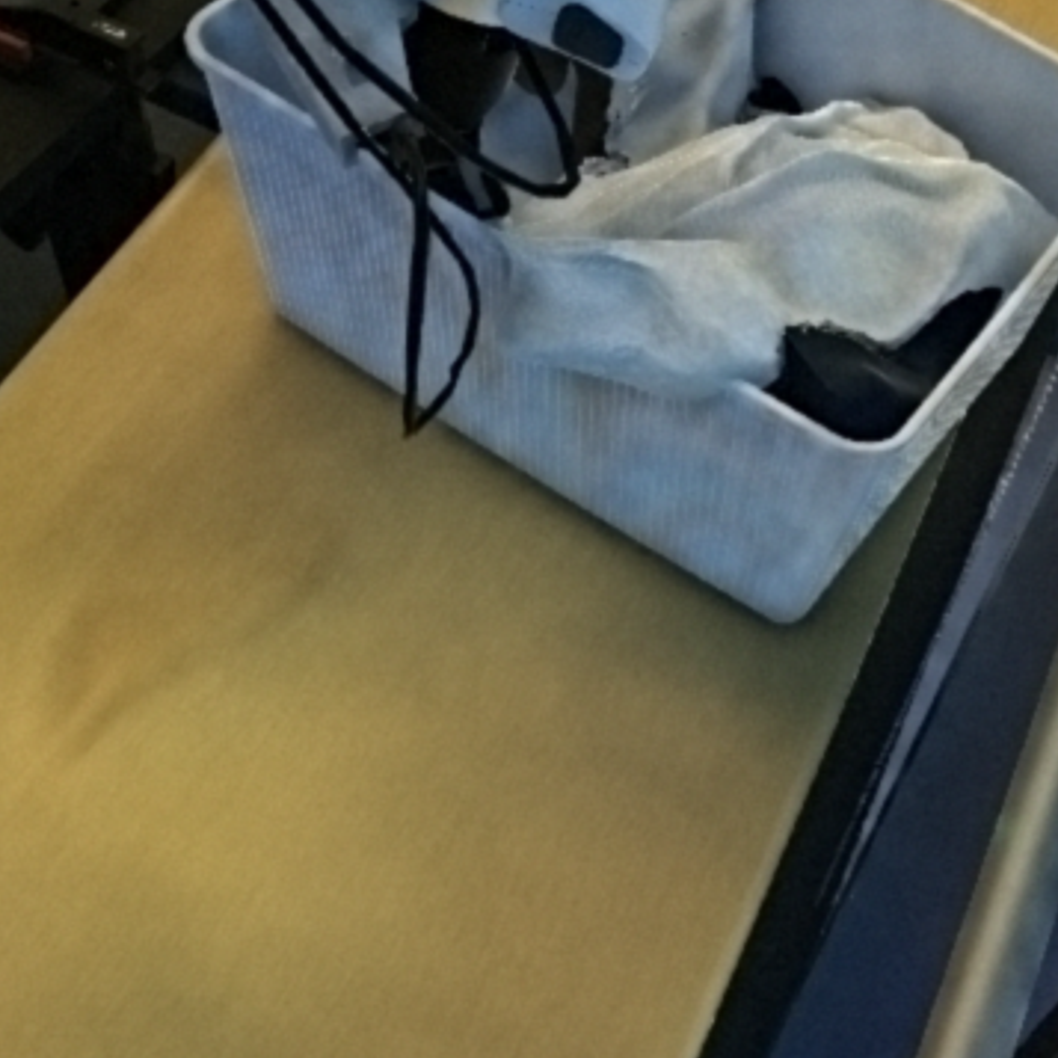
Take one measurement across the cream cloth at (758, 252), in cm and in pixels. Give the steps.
Real span: about 24.9 cm
Opposite edges: (495, 329), (1010, 180)
Span in the image = sqrt((1010 - 495)^2 + (329 - 180)^2) = 536 px
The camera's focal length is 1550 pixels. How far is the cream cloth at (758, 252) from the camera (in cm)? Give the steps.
Distance from the camera = focal length * real span / span in the image = 1550 * 24.9 / 536 = 72.0 cm
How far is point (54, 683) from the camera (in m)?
0.717
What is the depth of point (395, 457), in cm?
80.5
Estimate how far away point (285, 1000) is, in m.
0.660
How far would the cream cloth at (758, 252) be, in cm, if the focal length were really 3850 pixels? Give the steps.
Distance from the camera = focal length * real span / span in the image = 3850 * 24.9 / 536 = 178.9 cm
